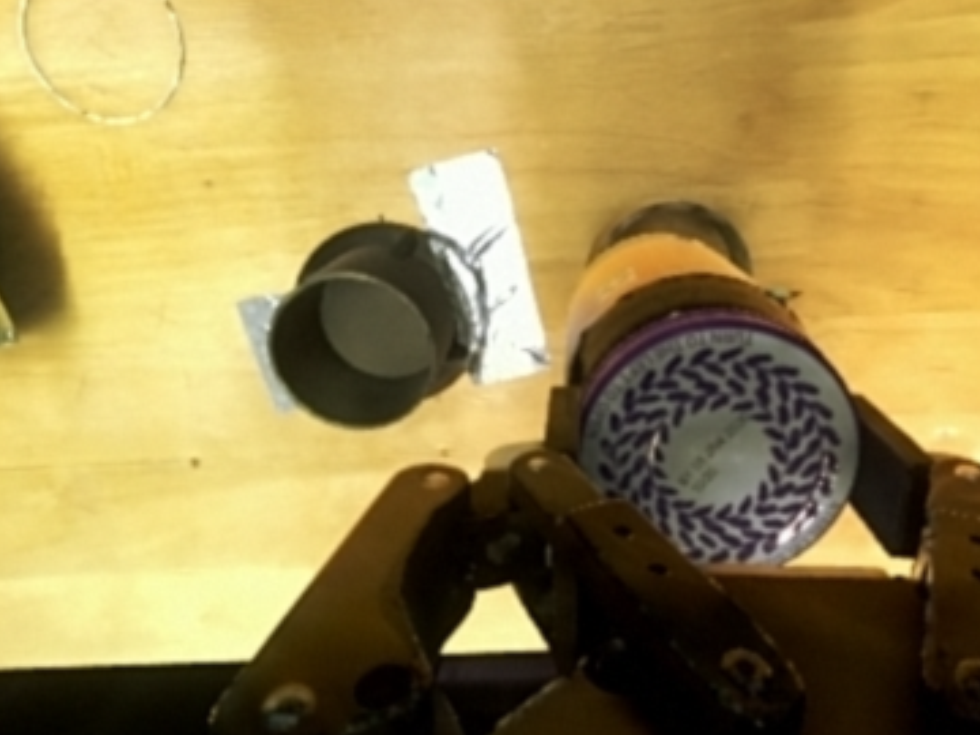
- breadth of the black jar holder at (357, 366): 9.1 centimeters
